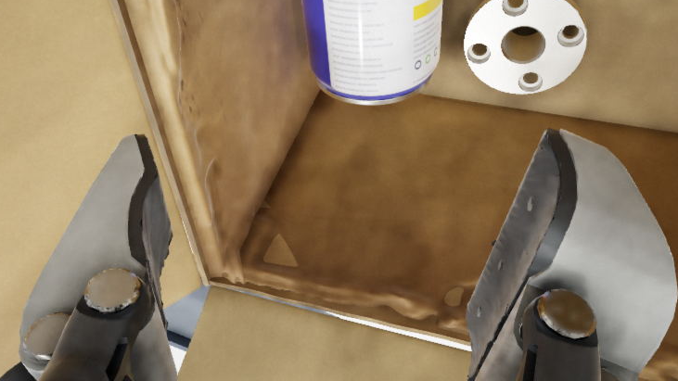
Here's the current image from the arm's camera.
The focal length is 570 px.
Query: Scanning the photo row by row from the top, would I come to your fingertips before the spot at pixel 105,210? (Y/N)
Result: Y.
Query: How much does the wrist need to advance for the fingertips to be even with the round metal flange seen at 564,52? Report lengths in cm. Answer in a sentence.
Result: In the pointing direction, the distance still to close between the jaws and the round metal flange seen at 564,52 is 13.1 cm.
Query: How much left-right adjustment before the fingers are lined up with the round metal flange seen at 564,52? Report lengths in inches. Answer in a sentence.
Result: The arm's lateral step to align the jaws with the round metal flange seen at 564,52 is 4.1 in to the right.
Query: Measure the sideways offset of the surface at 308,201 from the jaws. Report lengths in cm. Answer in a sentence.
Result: The sideways correction needed to align the end effector with the surface at 308,201 is 1.5 cm to the left.
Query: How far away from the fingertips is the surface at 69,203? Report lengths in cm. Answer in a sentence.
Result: The surface at 69,203 sits 10.0 cm from the gripper's fingertips.
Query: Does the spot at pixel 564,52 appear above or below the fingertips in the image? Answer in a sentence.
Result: The spot at pixel 564,52 appears above the fingertips in the image.
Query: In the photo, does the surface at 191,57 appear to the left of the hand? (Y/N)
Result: Y.
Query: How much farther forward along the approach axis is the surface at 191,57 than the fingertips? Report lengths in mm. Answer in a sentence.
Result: The gripper's remaining advance to be level with the surface at 191,57 is 66 mm.
